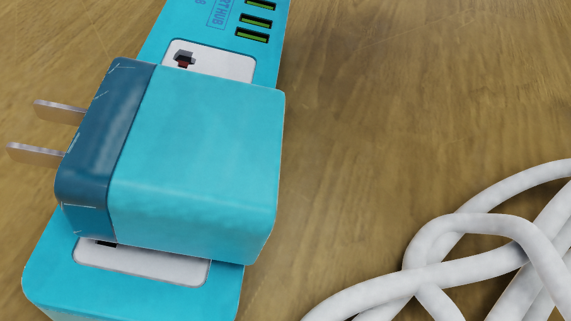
which one closer to camera, the surface at (274,243) or the small blue charger plug at (177,184)?
Options: the surface at (274,243) | the small blue charger plug at (177,184)
the small blue charger plug at (177,184)
Figure out whether the surface at (375,168) or the surface at (358,31) is nearer the camera.
Options: the surface at (375,168) | the surface at (358,31)
the surface at (375,168)
From the camera's point of view, which is nearer: the surface at (87,206) or the surface at (339,189)?
Options: the surface at (339,189) | the surface at (87,206)
the surface at (87,206)
camera to the surface at (406,246) distance pls
Options: 29cm | 7cm | 14cm
14cm
If I'm looking through this camera, how far away is the surface at (32,131)?
Options: 13cm | 8cm | 21cm | 5cm
13cm
